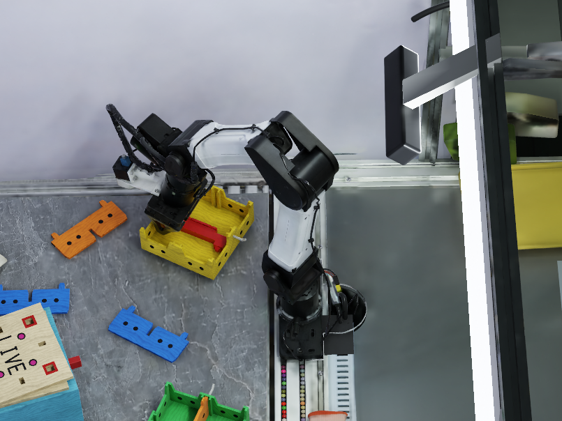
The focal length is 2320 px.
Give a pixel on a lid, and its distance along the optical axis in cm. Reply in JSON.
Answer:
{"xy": [3, 345], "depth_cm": 363.2}

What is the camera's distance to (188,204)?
3.825 meters

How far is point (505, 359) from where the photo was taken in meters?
2.580

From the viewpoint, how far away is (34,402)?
358.4cm

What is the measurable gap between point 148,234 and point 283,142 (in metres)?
0.470

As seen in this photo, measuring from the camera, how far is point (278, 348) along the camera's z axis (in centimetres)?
379.6

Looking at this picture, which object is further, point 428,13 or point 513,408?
point 428,13

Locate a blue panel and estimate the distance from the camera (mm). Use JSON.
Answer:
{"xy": [128, 322], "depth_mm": 3821}

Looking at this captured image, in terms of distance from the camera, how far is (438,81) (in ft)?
9.455

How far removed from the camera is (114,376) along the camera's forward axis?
3.765 m

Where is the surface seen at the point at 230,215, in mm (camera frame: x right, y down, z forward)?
(-85, 9, 3938)

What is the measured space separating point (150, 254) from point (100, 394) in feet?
0.943

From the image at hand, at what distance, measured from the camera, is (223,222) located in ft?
12.894

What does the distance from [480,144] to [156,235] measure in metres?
1.194

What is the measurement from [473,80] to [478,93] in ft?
0.277

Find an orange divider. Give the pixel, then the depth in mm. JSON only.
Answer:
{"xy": [77, 233], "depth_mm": 3933}

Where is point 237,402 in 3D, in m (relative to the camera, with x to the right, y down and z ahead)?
(-0.071, 0.310, 3.729)

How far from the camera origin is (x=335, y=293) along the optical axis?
3825mm

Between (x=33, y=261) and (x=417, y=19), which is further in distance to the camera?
(x=33, y=261)
